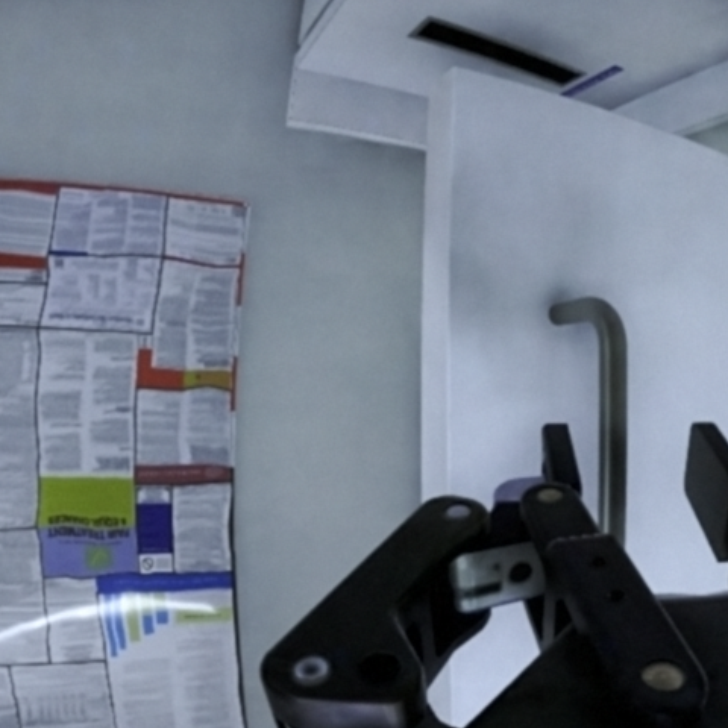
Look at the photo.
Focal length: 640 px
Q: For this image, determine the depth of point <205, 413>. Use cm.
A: 99.8 centimeters
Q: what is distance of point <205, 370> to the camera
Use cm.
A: 100.4 centimeters
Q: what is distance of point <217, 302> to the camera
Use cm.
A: 101.8 centimeters
